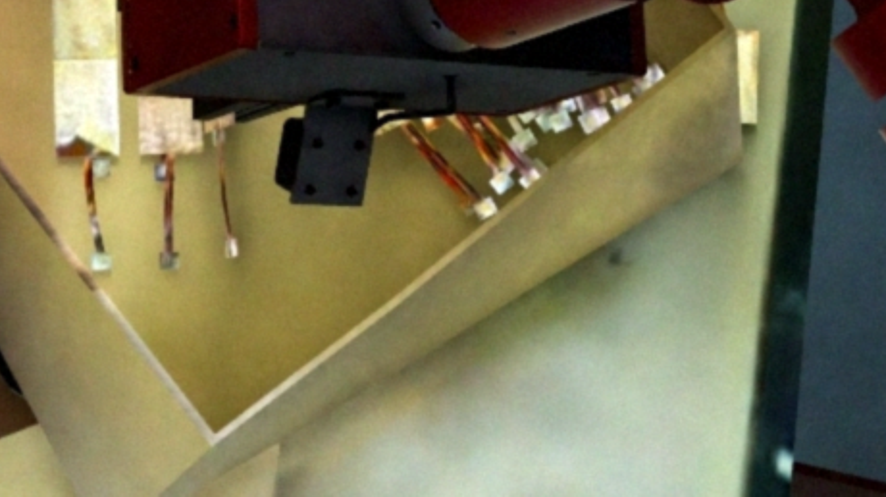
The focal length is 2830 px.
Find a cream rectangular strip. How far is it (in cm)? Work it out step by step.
Pixel: (95, 14)
Edges: (55, 117), (118, 115)
Span in the image = sqrt((118 - 55)^2 + (117 - 115)^2) = 63 px
Physical span: about 2.3 cm
Distance = focal length * physical span / span in the image = 2830 * 2.3 / 63 = 103.3 cm
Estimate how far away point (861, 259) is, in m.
1.78
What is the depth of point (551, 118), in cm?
102.8
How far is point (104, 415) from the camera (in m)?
0.96
